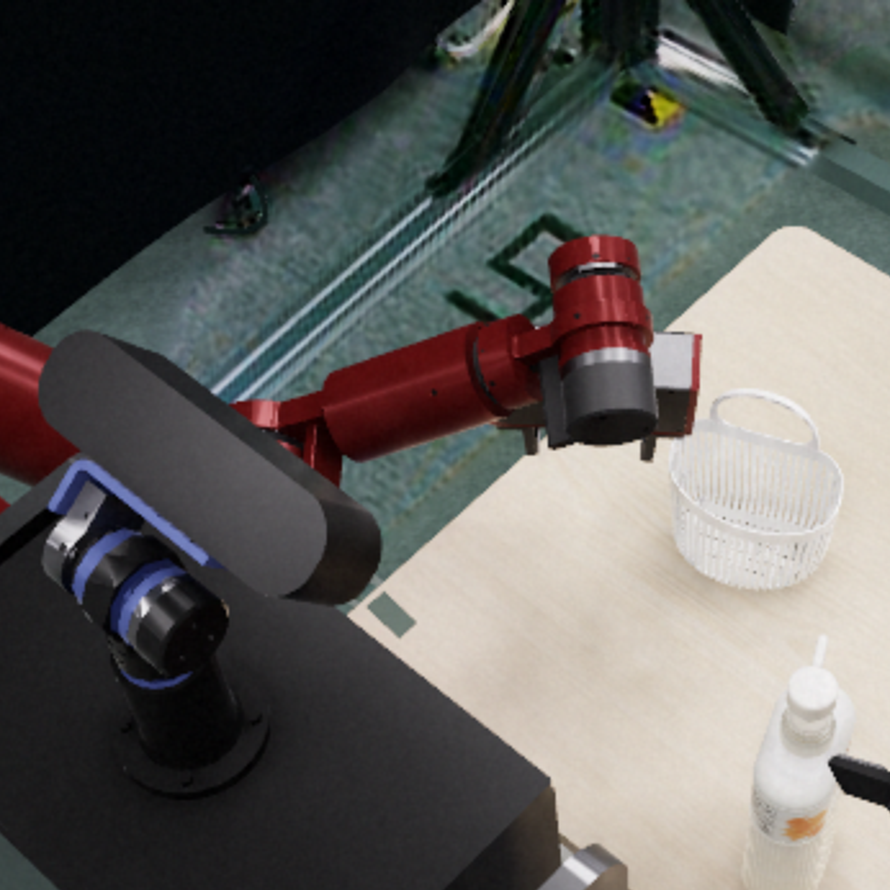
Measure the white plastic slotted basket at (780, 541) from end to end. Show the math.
True span ≈ 16.1 cm
Edge pixels: (756, 389), (756, 589)
Apparent span = 589 - 389 = 200 px
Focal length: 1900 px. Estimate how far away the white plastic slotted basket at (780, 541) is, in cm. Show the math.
Depth = focal length * true span / apparent span = 1900 * 16.1 / 200 = 153.0 cm
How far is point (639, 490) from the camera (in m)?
1.59
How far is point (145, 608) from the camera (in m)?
0.74
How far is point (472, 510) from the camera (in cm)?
159.0
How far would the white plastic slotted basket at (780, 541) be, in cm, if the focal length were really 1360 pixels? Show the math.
Depth = focal length * true span / apparent span = 1360 * 16.1 / 200 = 109.5 cm
